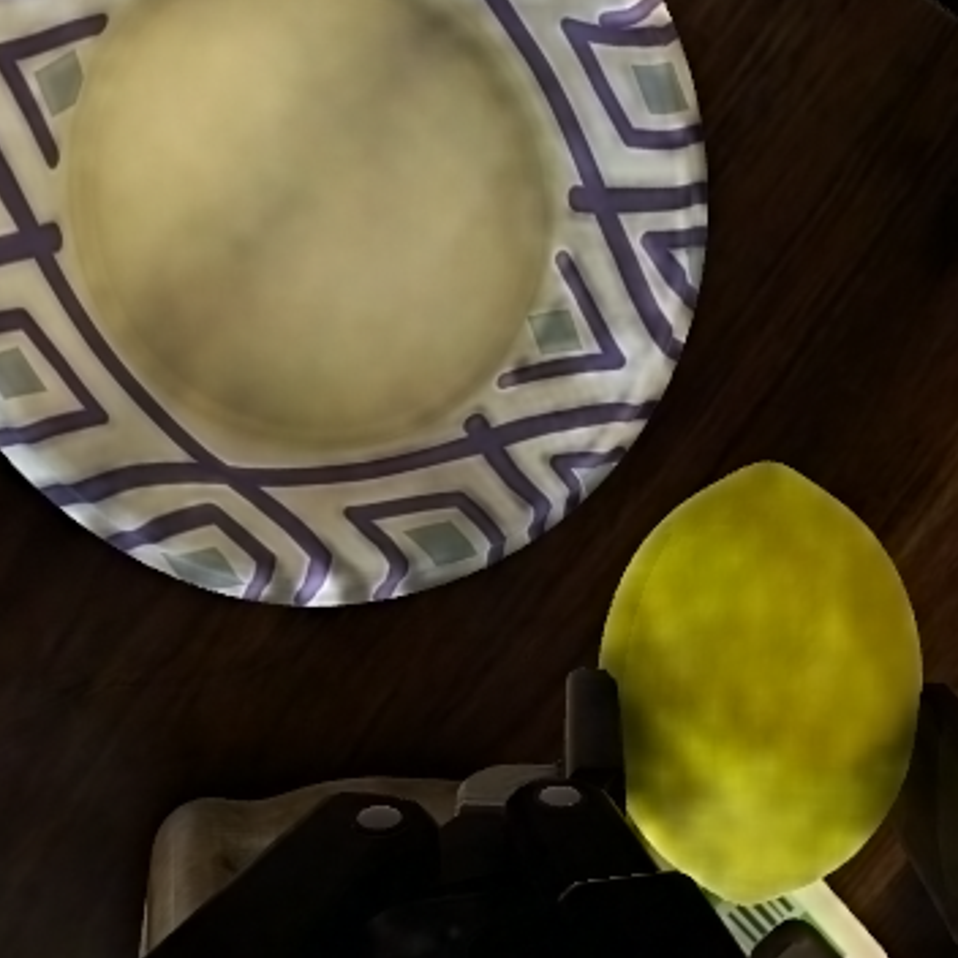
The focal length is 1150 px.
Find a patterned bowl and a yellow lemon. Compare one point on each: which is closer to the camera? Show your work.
Patterned bowl: pixel (265, 140), depth: about 23.7 cm
Yellow lemon: pixel (777, 608), depth: about 14.6 cm
Compare the depths: 14.6 < 23.7
Closer: yellow lemon
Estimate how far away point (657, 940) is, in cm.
9.0
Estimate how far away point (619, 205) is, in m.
0.243
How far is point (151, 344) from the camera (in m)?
0.243
